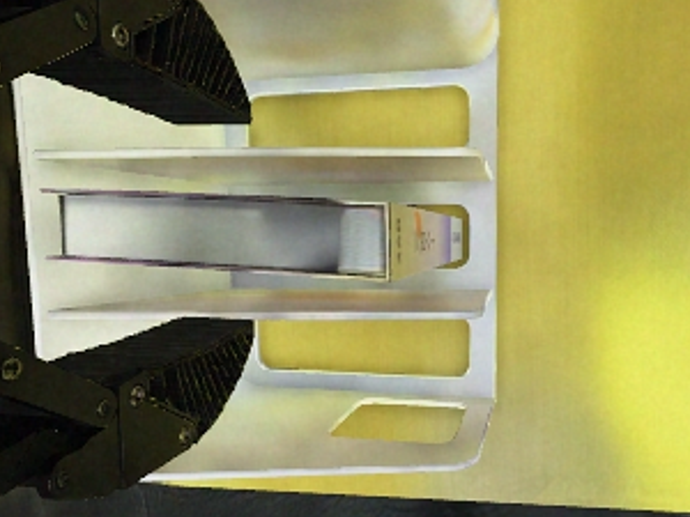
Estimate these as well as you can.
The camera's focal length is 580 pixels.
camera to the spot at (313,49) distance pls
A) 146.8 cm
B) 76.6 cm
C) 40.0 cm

C

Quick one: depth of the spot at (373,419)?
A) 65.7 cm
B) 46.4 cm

B

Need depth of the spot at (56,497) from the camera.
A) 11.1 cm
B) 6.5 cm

A

